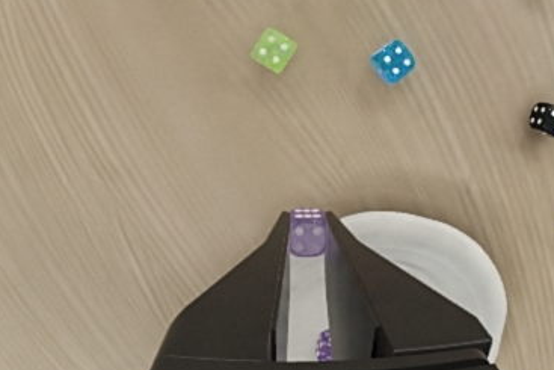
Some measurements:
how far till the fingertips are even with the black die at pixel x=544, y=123 Approx. 25 millimeters
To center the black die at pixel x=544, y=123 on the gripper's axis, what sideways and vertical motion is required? Right by 112 millimeters; up by 38 millimeters
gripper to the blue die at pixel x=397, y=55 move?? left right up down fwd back Right by 37 millimeters; up by 62 millimeters; forward by 24 millimeters
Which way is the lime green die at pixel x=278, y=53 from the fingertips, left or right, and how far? Left by 11 millimeters
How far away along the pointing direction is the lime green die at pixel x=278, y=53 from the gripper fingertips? Approx. 24 millimeters
